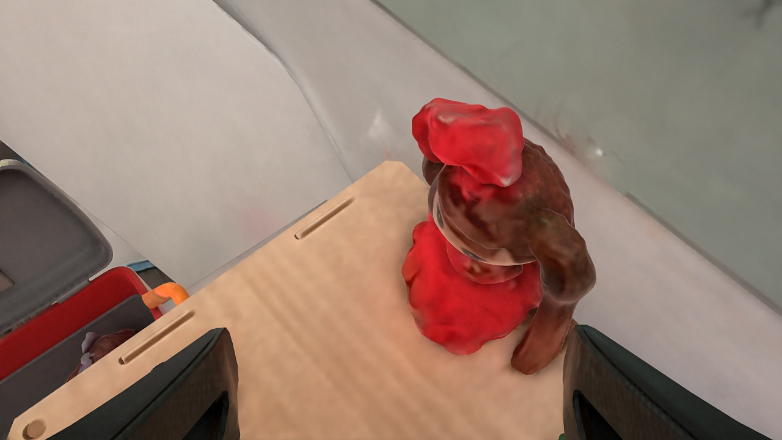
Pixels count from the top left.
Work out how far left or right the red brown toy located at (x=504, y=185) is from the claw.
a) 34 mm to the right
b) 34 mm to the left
a)
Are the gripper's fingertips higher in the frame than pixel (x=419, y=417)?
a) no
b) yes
b)
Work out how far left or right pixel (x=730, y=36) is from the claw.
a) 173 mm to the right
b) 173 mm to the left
a)
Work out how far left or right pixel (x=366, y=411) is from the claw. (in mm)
11 mm to the left
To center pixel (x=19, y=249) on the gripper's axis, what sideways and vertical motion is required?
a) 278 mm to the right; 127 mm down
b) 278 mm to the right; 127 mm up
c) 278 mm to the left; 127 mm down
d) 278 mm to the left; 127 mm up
c)
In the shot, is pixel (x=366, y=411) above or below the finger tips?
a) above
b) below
b)
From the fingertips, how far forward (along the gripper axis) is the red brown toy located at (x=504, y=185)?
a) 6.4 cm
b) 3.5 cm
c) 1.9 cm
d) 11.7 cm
a)
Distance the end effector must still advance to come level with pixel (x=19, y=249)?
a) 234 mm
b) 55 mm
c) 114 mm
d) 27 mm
a)
